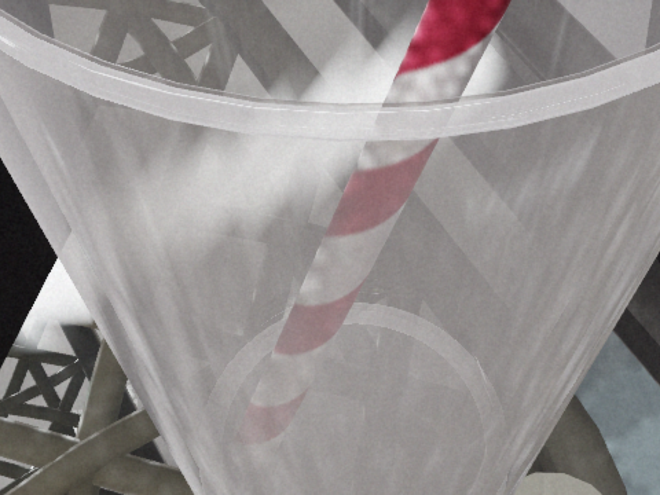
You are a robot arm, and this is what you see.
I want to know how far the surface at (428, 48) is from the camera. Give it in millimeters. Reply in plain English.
From the viewpoint of this photo, the surface at (428, 48) is 84 mm away.
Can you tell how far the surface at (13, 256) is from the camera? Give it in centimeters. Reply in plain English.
The camera is separated from the surface at (13, 256) by 7.9 cm.
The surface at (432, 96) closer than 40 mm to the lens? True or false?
false
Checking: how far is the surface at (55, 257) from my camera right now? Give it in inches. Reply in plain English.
Relative to the camera, the surface at (55, 257) sits at a depth of 3.6 in.
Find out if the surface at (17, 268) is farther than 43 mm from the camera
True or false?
true
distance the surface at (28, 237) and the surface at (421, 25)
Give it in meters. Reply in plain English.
The estimated distance from the surface at (421, 25) to the surface at (28, 237) is 0.040 m.
